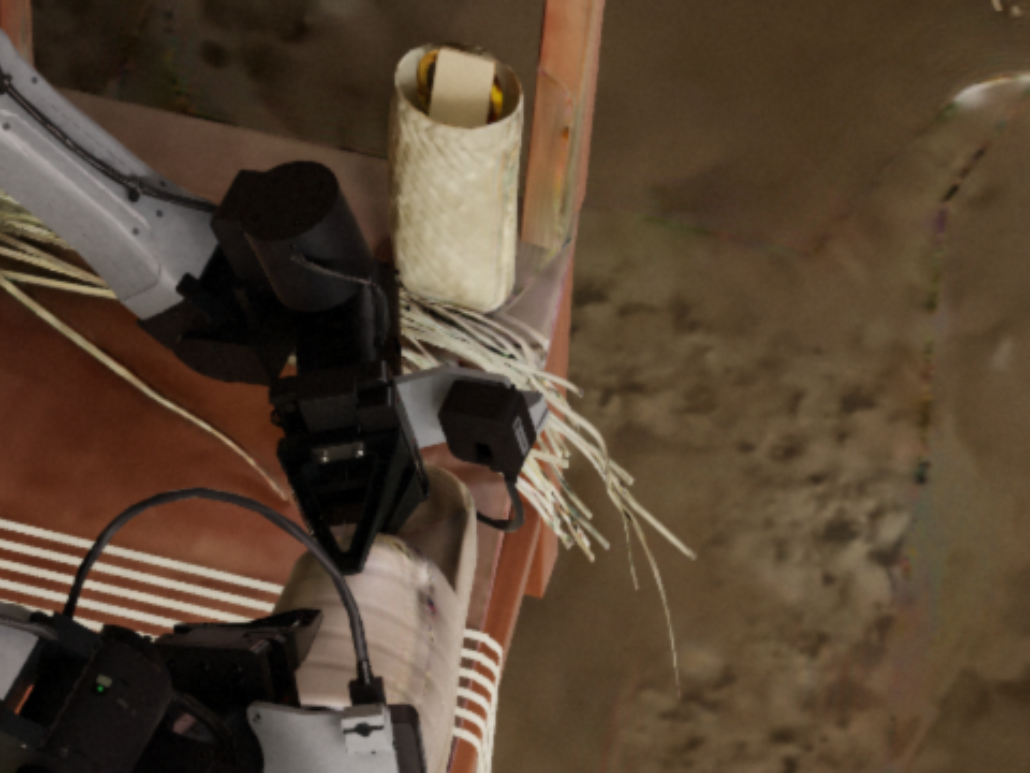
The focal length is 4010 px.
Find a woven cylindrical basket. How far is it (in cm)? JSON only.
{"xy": [440, 256], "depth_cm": 239.0}
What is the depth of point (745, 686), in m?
2.798
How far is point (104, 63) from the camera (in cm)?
311.0
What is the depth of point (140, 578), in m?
2.304
